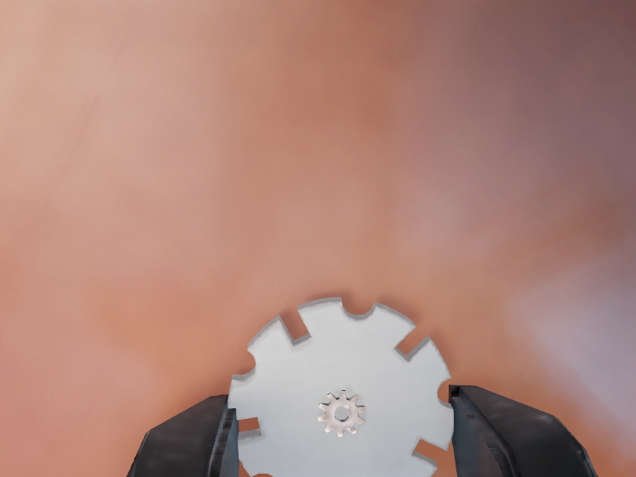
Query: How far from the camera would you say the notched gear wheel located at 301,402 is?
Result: ~118 mm.
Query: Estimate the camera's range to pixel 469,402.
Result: ~113 mm.
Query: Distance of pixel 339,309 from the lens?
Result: ~115 mm.
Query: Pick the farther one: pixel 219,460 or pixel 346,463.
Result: Pixel 346,463.
